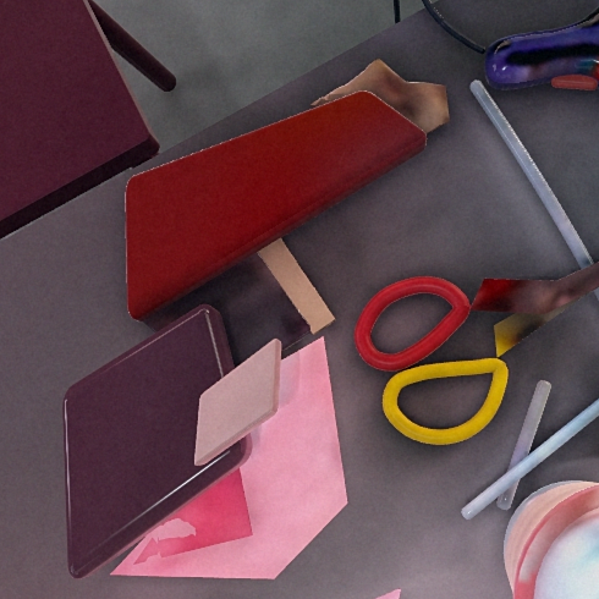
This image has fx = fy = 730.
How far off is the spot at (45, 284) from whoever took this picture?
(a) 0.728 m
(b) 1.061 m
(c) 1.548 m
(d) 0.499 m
d
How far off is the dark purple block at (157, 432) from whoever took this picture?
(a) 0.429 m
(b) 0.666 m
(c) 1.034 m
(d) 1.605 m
a
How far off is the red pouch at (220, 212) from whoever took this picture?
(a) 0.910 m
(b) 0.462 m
b
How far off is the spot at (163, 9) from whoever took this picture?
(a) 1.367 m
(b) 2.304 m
a
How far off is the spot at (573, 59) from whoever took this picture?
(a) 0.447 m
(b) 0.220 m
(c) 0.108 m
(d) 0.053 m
a
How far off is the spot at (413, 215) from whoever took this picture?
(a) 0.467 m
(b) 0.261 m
a
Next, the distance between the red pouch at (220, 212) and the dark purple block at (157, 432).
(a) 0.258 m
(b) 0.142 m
b
